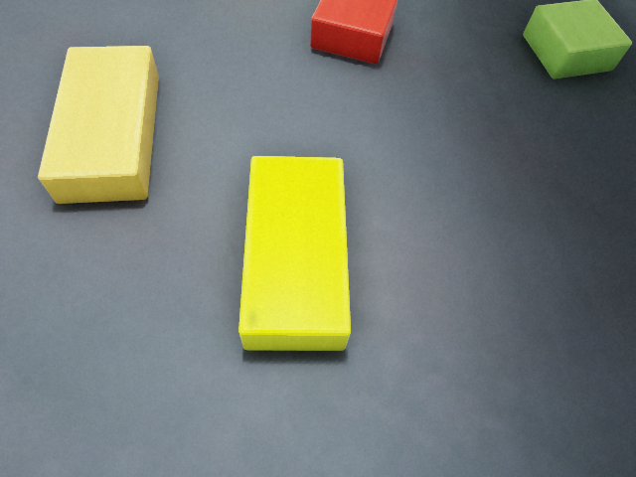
### distance from camera to the pale yellow block at (x=103, y=81) (millimeters)?
174 millimetres

### Please report the distance between the lens and the small green block at (x=599, y=50). Answer in millimeters.
200 millimetres

### The bright yellow block at (x=295, y=288) closer than 220 millimetres to the lens?
Yes

### Measure the pale yellow block at (x=103, y=81) to the bright yellow block at (x=295, y=288), straight line. Answer in millimeters.
105 millimetres

### distance camera the point at (x=60, y=163)
Answer in millimeters.
155 millimetres

### From where the camera stands, is the point at (x=123, y=108) or the point at (x=278, y=269) closer?
The point at (x=278, y=269)

### Which one's nearer, the point at (x=591, y=25) or the point at (x=307, y=340)?
The point at (x=307, y=340)

